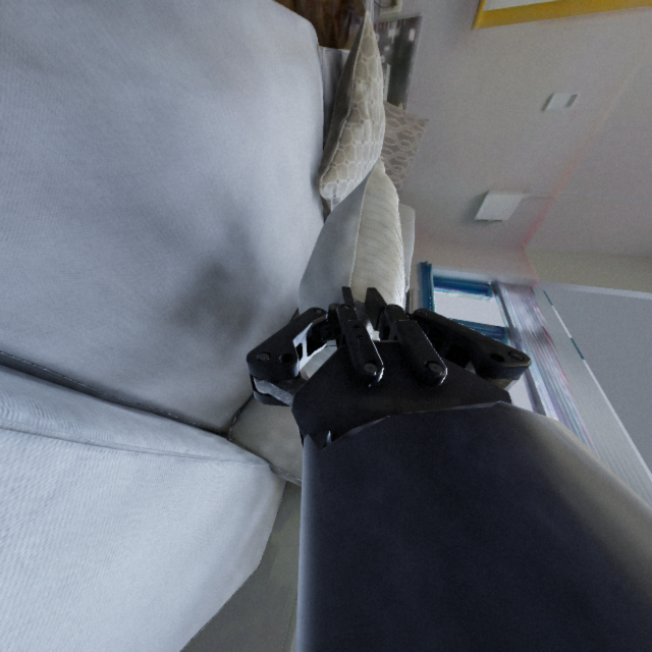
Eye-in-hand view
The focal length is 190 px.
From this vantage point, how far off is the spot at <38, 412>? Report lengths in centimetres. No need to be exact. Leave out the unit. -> 12
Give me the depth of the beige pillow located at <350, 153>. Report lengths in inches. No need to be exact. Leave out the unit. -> 23
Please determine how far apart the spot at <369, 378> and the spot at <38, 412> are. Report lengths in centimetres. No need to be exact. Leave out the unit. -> 21
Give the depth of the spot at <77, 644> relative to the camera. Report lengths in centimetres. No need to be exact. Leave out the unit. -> 15
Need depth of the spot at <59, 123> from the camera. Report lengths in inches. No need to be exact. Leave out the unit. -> 5
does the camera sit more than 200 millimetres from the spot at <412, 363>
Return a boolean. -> false
